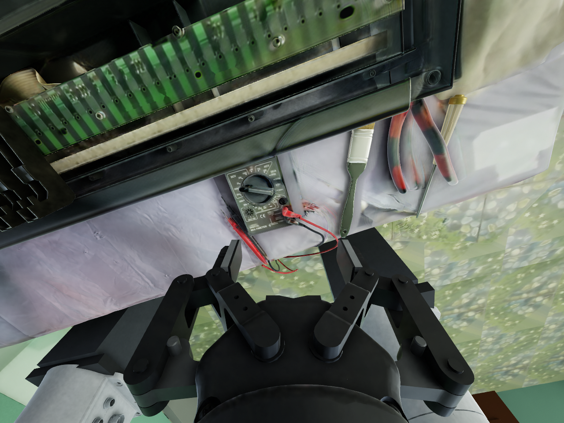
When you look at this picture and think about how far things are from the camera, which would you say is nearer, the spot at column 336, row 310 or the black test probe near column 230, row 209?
Should be the spot at column 336, row 310.
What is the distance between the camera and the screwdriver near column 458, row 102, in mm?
About 211 mm from the camera.
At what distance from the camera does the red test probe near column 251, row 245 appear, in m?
Around 0.295 m.
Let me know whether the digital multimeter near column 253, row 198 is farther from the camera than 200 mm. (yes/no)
Yes
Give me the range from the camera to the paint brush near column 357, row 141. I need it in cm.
23.2 cm, roughly.
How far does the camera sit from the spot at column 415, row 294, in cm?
About 11.6 cm.
